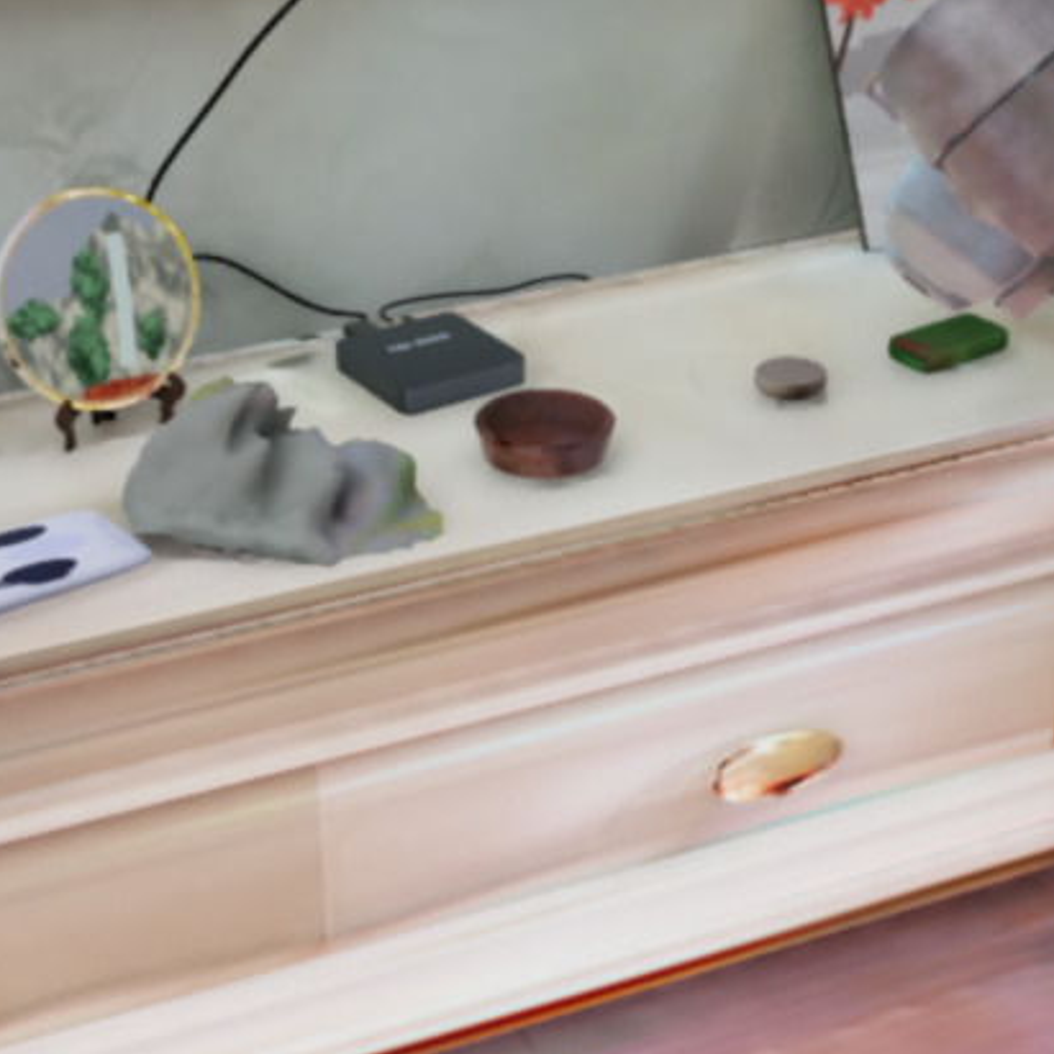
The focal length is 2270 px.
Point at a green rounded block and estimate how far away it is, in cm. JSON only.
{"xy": [988, 339], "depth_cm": 155.1}
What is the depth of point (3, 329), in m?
1.46
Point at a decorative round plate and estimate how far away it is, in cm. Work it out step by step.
Location: (132, 319)
Opposite edges: (94, 187), (94, 409)
Span in pixels = 409 − 187 = 222 px
Physical span ≈ 14.5 cm
Distance = focal length × physical span / span in pixels = 2270 × 14.5 / 222 = 148.3 cm
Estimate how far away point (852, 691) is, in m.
1.58
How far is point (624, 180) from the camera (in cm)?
176.0
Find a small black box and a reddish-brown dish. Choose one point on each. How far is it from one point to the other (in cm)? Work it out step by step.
Small black box: pixel (429, 375), depth ≈ 153.0 cm
Reddish-brown dish: pixel (573, 419), depth ≈ 147.6 cm
Gap across the image ≈ 9.6 cm
Depth gap = 153.0 − 147.6 = 5.4 cm
Total distance = √(gap across the image² + depth gap²) = √(9.6² + 5.4²) = 11.0 cm
